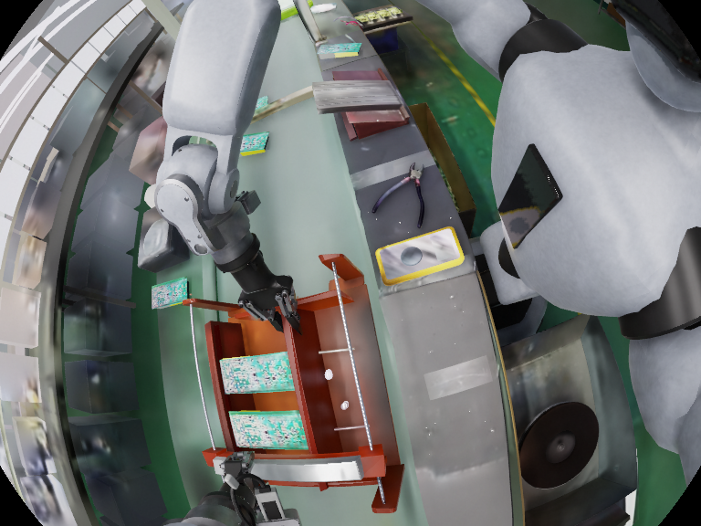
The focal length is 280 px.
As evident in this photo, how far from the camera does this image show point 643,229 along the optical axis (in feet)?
0.405

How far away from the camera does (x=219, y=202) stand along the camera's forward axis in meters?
0.280

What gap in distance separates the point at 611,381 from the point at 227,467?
0.948 metres

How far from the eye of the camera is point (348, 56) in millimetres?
834

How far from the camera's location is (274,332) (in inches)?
22.85

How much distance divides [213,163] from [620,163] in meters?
0.380

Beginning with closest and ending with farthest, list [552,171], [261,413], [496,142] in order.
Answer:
[552,171] < [496,142] < [261,413]

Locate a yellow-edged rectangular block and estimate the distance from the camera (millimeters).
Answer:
(425, 247), 550 millimeters

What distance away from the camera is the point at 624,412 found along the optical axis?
426 mm

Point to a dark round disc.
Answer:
(554, 457)

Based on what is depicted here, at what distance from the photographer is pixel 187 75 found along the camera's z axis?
0.650ft

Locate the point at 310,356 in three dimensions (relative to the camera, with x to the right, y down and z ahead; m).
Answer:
(-0.072, 0.171, 0.486)

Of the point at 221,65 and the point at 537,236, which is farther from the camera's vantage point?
the point at 537,236

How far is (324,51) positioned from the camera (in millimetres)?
833

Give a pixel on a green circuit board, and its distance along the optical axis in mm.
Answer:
[276,377], 439 mm

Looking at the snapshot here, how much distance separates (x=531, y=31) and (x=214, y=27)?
329mm

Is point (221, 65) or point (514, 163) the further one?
point (514, 163)

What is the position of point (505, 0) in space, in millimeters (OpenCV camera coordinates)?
(175, -297, 179)

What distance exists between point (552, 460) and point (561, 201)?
0.753m

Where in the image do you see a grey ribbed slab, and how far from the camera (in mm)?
(368,90), 678 mm

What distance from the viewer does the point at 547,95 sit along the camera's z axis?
17.6 centimetres
